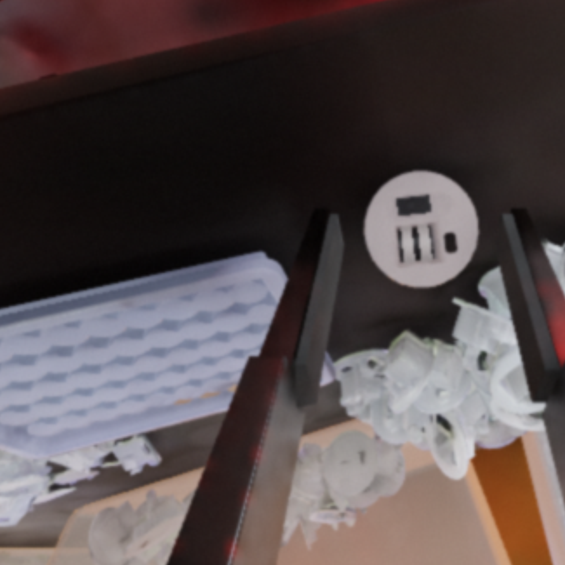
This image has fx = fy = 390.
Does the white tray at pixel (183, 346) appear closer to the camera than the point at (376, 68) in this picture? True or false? false
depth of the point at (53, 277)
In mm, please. 149mm or so.
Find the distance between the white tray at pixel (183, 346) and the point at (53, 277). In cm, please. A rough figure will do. Straight line: 5cm.
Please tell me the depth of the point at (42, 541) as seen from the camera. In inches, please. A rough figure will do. Looks like 17in.
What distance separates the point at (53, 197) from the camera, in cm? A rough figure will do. It's roughly 12cm from the lens.
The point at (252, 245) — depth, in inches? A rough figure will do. 5in, roughly.
